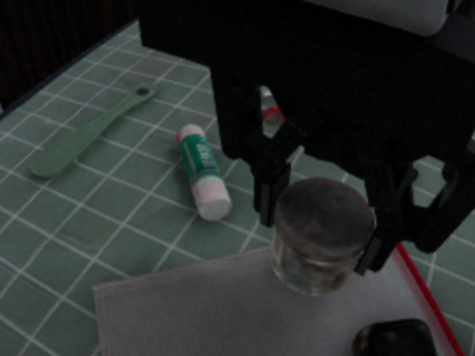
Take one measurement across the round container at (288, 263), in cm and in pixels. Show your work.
True size: about 5.0 cm
Edges: (271, 253), (349, 279)
Size in pixels = sqrt((349 - 271)^2 + (279 - 253)^2) = 82 px
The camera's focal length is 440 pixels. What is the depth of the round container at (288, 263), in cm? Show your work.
Depth = focal length * true size / size in pixels = 440 * 5.0 / 82 = 26.8 cm
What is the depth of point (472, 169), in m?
0.148
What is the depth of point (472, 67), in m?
0.068
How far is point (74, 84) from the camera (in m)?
0.479
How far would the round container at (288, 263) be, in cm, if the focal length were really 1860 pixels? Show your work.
Depth = focal length * true size / size in pixels = 1860 * 5.0 / 82 = 113.4 cm
